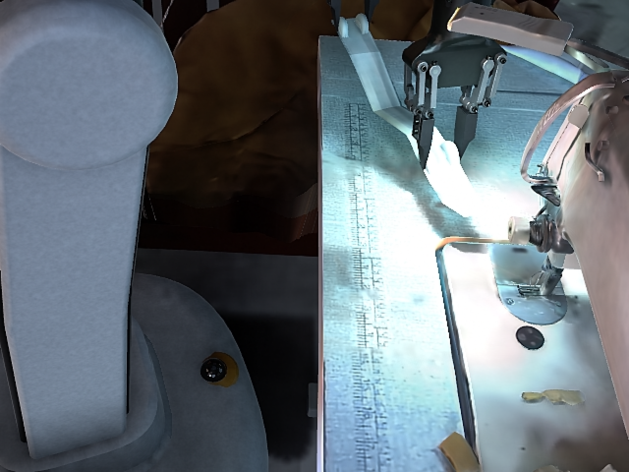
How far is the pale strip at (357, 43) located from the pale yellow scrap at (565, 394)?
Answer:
Approx. 474 millimetres.
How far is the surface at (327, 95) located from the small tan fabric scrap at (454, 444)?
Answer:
Approx. 453 millimetres.
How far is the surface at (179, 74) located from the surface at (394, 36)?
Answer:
Approx. 382 millimetres.
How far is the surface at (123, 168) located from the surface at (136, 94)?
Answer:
Approx. 103 millimetres.
